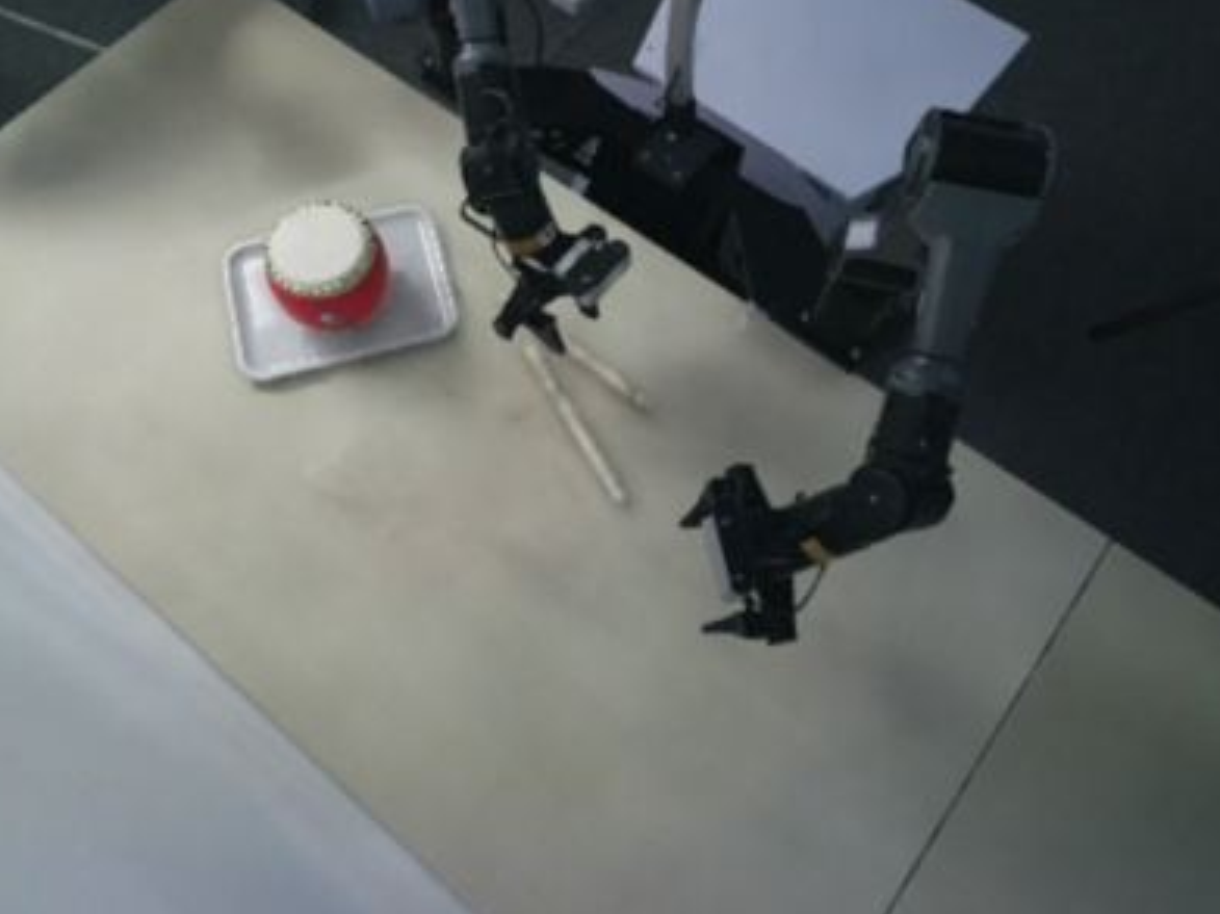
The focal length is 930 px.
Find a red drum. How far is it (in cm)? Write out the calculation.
Position in the image: (341, 291)
Opposite edges: (327, 202), (327, 333)
Size in pixels = 333 - 202 = 131 px
Real size: about 14.6 cm
Depth = focal length * real size / size in pixels = 930 * 14.6 / 131 = 103.6 cm
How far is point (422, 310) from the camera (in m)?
1.12
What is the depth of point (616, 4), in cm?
234.5
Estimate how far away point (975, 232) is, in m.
0.67
